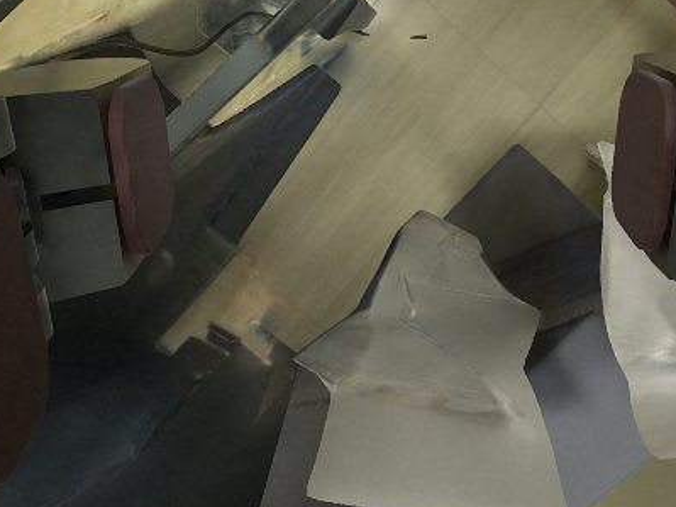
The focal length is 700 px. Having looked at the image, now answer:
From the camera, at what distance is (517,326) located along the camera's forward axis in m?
0.538

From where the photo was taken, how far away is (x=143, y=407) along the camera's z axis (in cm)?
129.0

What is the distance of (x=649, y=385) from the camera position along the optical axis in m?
0.392

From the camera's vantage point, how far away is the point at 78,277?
0.117m

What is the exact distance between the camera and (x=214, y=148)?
44.64 inches

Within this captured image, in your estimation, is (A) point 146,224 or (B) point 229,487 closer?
(A) point 146,224

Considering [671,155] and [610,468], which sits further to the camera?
[610,468]

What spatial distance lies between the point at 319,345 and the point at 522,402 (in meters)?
0.182

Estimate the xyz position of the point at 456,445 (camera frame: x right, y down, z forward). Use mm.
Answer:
(84, 135, 485)

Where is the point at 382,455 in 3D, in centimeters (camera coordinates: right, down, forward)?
(3.3, 14.7, 50.6)

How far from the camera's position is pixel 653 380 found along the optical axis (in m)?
0.391

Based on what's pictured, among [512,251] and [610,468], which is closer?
[610,468]

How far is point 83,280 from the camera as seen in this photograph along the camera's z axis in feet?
0.385

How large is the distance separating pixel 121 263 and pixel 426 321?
487 mm

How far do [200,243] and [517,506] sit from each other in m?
0.836

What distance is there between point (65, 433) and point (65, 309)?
0.249 meters

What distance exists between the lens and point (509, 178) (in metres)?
0.984
